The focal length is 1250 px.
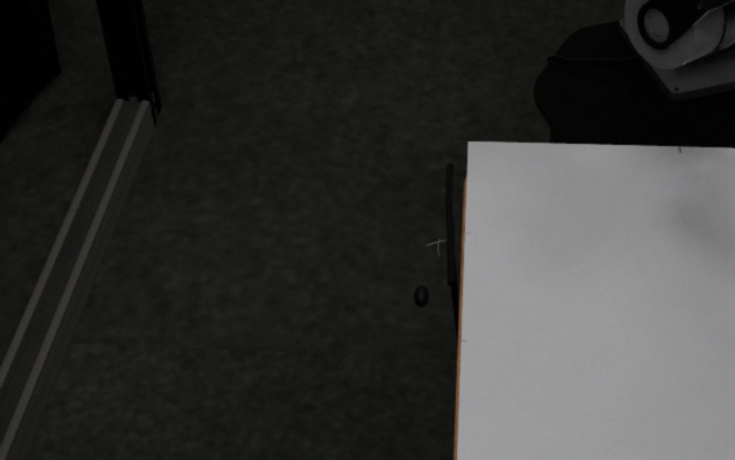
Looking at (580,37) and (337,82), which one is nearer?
(580,37)

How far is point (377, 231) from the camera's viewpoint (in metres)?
2.046

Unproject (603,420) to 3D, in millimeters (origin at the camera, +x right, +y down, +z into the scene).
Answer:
(183, 147, 965)

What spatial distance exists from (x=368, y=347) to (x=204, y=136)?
579mm

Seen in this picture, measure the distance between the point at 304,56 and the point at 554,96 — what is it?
2.425ft

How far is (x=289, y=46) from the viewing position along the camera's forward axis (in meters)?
2.418

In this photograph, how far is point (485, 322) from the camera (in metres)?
1.038

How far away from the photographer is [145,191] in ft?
6.994

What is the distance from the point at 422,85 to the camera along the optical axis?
2319 millimetres

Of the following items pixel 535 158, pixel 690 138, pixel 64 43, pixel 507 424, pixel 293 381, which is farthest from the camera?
pixel 64 43

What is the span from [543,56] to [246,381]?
928 mm

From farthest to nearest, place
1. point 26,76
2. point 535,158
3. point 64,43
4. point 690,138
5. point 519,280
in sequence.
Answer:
1. point 64,43
2. point 26,76
3. point 690,138
4. point 535,158
5. point 519,280

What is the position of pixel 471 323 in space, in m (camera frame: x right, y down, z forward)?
(0.087, 0.078, 1.038)

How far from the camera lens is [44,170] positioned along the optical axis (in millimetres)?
2177

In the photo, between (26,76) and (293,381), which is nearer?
(293,381)

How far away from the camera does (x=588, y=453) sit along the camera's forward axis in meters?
0.943

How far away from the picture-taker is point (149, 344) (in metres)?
1.886

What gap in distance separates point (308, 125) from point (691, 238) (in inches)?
48.09

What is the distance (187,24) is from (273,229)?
0.621 metres

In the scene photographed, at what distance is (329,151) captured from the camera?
2.193 meters

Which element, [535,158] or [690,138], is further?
[690,138]

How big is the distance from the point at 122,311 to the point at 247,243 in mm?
234

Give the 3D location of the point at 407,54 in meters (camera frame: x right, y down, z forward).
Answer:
(0.076, -0.336, 2.389)
